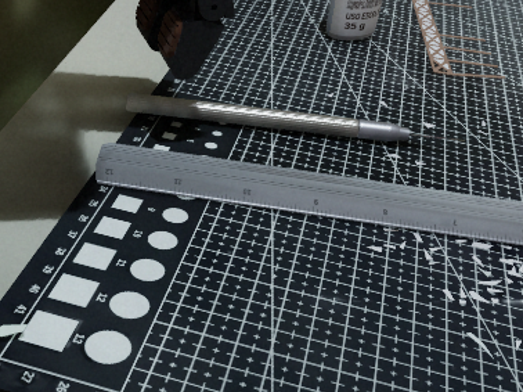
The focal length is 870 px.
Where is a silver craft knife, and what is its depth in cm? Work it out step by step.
Pixel: (323, 122)
Edge pixels: (127, 101), (455, 139)
Size in the image = sqrt((455 - 127)^2 + (139 - 101)^2) = 330 px
Real size: about 14.1 cm
Distance = focal length * real size / size in the image = 870 * 14.1 / 330 = 37.2 cm
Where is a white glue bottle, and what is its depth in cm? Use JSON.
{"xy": [360, 11], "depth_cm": 46.4}
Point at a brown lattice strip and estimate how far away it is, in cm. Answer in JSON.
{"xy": [422, 13], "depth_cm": 52.5}
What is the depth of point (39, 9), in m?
1.256
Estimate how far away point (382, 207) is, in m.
0.319
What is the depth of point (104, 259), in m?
0.280
